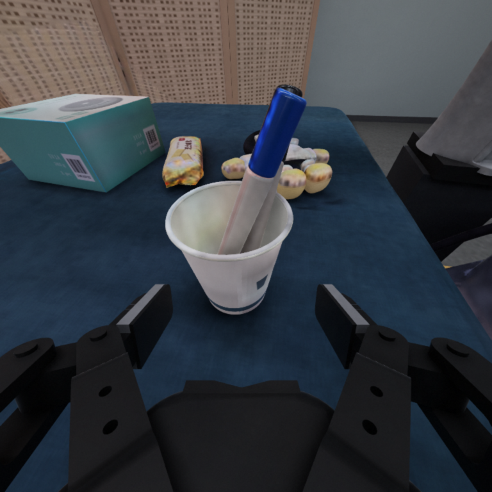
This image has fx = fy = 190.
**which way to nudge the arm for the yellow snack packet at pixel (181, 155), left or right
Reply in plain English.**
In this image, the yellow snack packet at pixel (181, 155) sits on the gripper's left.

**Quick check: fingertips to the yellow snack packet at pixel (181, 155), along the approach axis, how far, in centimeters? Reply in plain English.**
The approach depth from the fingertips to the yellow snack packet at pixel (181, 155) is about 23.6cm.

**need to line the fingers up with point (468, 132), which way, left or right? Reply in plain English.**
To grasp point (468, 132), the jaws have to slide right.

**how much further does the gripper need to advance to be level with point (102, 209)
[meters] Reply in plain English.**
Only counting the approach direction, point (102, 209) is forward of the fingertip plane by 0.162m.

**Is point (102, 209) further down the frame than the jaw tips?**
No.

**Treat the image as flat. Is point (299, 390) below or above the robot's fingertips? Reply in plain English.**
Point (299, 390) appears below the robot's fingertips in the image.

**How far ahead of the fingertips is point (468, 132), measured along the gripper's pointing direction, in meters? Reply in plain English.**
The fingertips would come level with point (468, 132) after a forward move of 0.219m.

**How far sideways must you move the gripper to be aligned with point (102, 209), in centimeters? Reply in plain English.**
The sideways correction needed to align the end effector with point (102, 209) is 19.7cm to the left.

